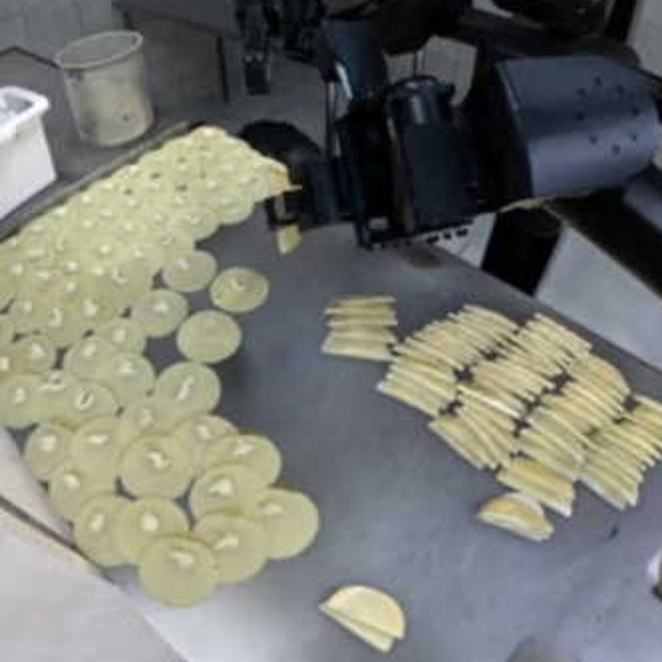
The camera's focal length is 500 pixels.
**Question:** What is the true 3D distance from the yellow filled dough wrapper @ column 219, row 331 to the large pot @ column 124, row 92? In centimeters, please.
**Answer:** Roughly 58.1 centimeters.

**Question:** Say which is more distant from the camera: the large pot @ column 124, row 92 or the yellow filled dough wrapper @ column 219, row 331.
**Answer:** The large pot.

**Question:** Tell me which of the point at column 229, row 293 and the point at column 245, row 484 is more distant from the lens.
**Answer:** The point at column 229, row 293.

